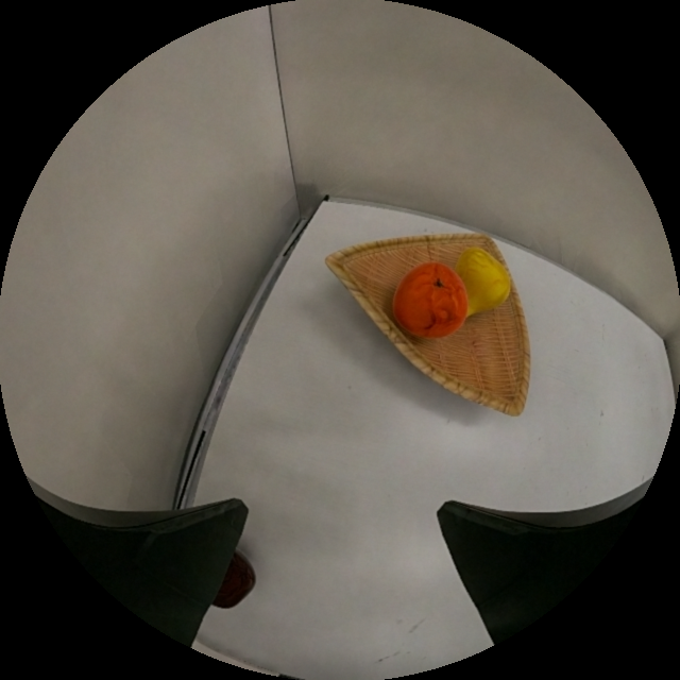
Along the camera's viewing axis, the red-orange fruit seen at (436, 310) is 0.165 meters out.
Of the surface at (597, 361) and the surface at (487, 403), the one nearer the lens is the surface at (487, 403).
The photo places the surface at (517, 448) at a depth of 0.186 meters.
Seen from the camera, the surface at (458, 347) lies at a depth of 0.220 meters.
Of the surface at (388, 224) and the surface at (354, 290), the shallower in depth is the surface at (354, 290).
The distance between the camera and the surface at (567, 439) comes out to 0.179 meters.
